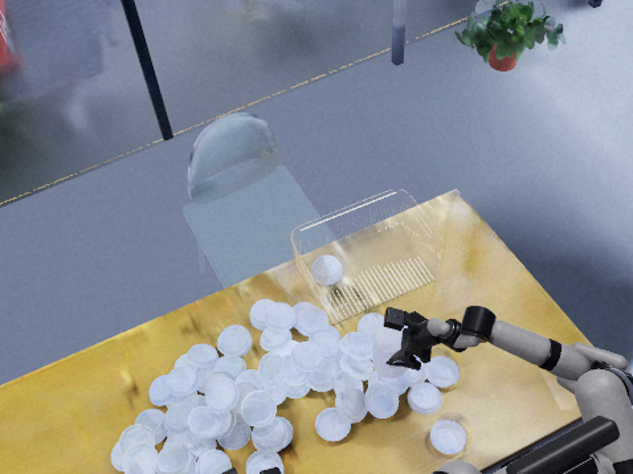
Estimate the camera's range to the clear ribbed bin located at 375,282. Report lengths in meters. Just the number.
Answer:
1.94
Along the viewing direction, how far away is the white lid located at 280,342 in meters? Just the number.
Answer:
1.96
camera to the surface at 191,360 distance pls
Report lengths in meters. Just the number.
Answer:
1.94
depth from camera for the surface at 281,438
Report lengths in meters. Just the number.
Answer:
1.79
what is distance of the surface at 282,437 to the camera
Report lengths in meters. Just the number.
Answer:
1.80
Checking: how far is the surface at 309,375 from my camera right now in meters? Just the number.
Answer:
1.88
